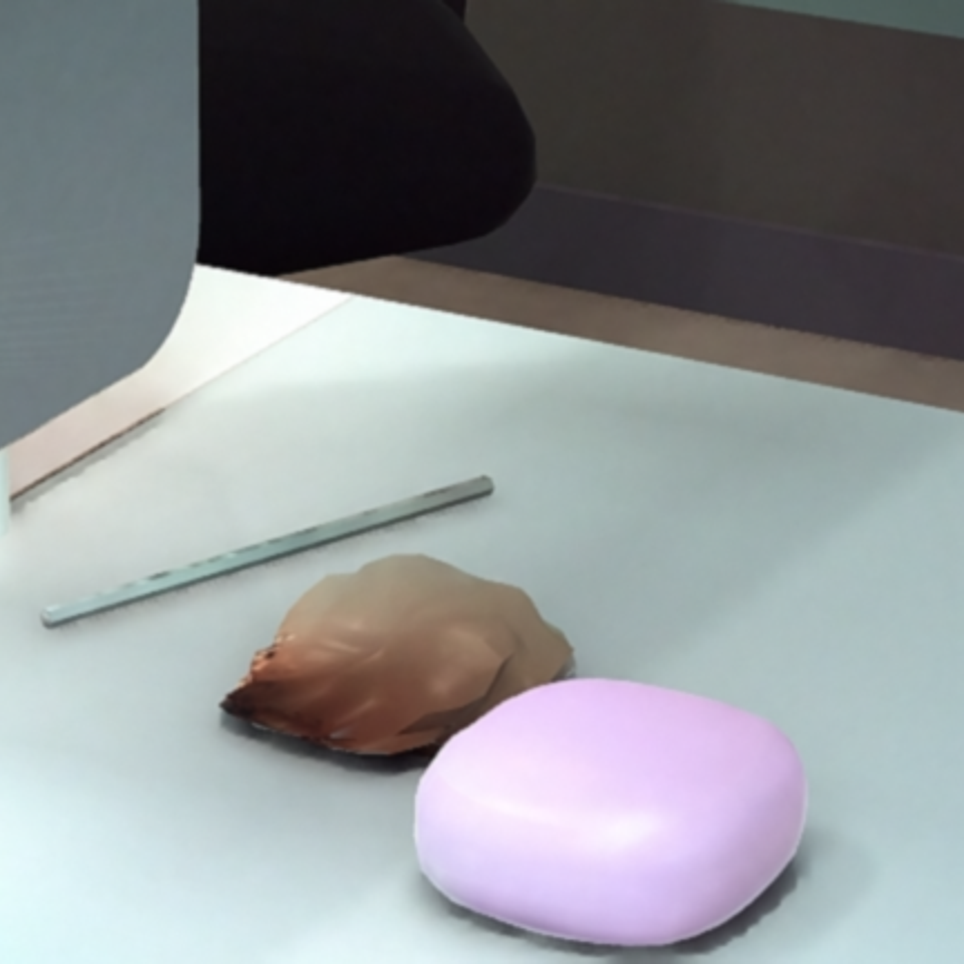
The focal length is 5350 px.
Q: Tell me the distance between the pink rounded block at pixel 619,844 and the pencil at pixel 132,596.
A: about 216 mm
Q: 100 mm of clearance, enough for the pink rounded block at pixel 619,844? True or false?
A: true
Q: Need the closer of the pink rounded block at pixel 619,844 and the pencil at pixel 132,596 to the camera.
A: the pink rounded block
